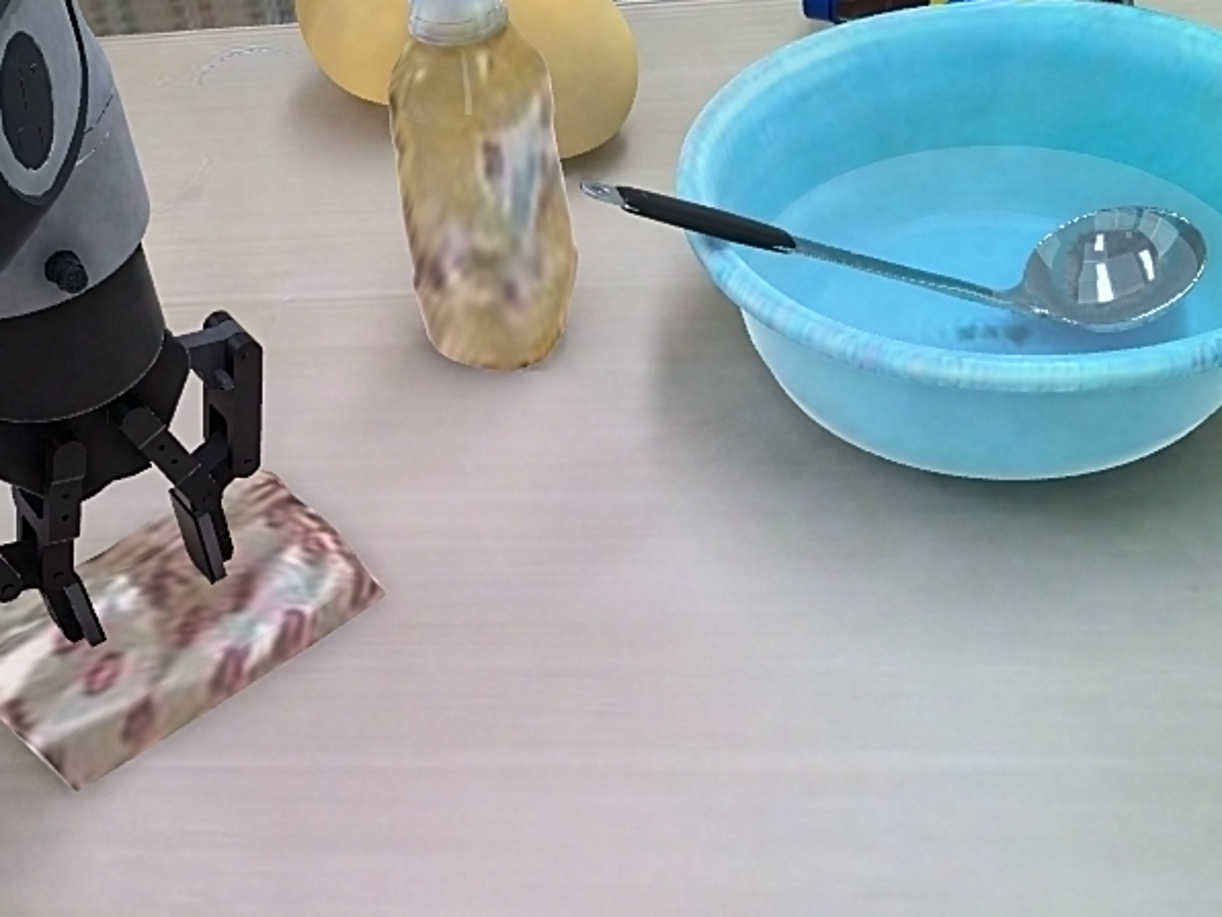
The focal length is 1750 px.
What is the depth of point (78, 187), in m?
0.515
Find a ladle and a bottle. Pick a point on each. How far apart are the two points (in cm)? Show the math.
Ladle: at (671, 208), depth ≈ 65.9 cm
Bottle: at (474, 103), depth ≈ 69.4 cm
Offset across the image ≈ 8.9 cm
Depth offset = 69.4 - 65.9 = 3.5 cm
Distance = √(offset across the image² + depth offset²) = √(8.9² + 3.5²) = 9.6 cm
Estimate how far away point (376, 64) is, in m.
0.885
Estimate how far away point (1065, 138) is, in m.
0.789
